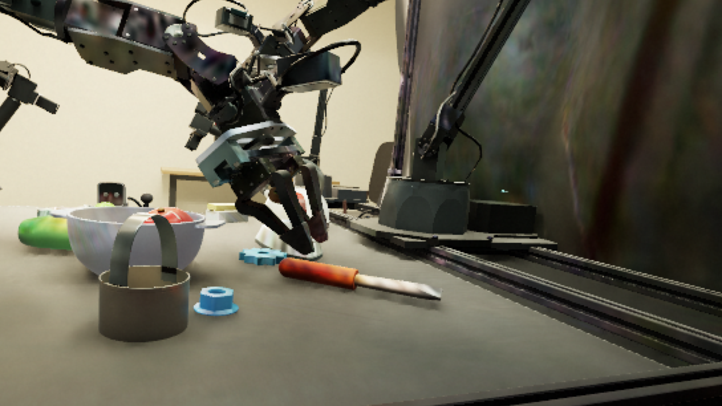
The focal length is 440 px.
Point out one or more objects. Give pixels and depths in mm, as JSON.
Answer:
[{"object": "light blue toy gear", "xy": [274, 258], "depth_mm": 462}, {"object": "blue hexagonal ring", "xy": [224, 299], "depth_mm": 303}, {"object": "metallic cookie cutter", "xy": [133, 315], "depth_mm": 238}, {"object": "knife", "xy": [327, 279], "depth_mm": 402}]

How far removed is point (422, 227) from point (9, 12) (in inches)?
20.33

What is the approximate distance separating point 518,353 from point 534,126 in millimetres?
541

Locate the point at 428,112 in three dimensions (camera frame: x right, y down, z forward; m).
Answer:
(0.132, -0.186, 0.943)

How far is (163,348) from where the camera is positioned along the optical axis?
0.784ft

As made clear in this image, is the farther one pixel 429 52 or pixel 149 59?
pixel 429 52

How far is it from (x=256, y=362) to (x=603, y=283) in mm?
477

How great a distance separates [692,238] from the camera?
50.3 cm

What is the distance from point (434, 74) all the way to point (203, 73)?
2.065 ft

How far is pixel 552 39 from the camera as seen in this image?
0.76 metres

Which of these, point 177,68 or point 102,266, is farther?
point 177,68

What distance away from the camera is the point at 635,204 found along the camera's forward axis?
0.56 m

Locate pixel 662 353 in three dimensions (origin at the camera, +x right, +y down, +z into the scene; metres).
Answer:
(0.215, 0.110, 0.337)

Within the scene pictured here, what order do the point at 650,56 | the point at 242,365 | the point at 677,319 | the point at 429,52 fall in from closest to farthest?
the point at 242,365 → the point at 677,319 → the point at 650,56 → the point at 429,52

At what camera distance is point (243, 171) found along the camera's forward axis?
367mm

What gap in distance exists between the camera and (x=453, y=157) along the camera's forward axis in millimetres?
881

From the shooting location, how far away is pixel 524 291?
0.45 meters

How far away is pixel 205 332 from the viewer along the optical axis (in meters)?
0.27
